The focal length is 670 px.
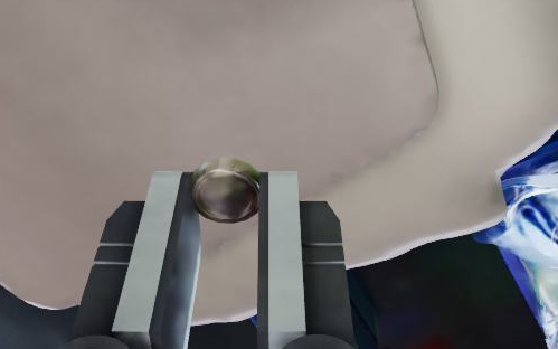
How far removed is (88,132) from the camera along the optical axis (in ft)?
1.216

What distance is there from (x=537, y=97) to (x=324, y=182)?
0.416ft

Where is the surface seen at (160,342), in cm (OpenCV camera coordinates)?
(-1.6, 2.3, 9.2)

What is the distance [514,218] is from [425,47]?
562mm

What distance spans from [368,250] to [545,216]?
0.448 m

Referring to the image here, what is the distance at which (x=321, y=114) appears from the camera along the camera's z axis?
1.189 feet

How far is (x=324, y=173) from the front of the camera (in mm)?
387

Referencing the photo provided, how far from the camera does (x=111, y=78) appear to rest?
1.143 feet

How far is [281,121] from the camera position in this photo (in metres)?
0.366

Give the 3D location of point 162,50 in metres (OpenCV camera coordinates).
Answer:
(-0.058, -0.062, 0.337)

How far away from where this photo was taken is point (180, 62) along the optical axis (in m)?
0.341

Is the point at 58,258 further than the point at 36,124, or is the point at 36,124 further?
the point at 58,258

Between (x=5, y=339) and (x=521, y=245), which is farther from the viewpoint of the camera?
(x=521, y=245)

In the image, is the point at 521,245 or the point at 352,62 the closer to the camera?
the point at 352,62

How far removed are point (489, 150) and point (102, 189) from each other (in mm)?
229

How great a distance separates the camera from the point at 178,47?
0.336 metres

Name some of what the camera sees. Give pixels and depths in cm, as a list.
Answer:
- small round disc [218, 195]: 12.1 cm

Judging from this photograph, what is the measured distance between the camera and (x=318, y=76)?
34.7 centimetres
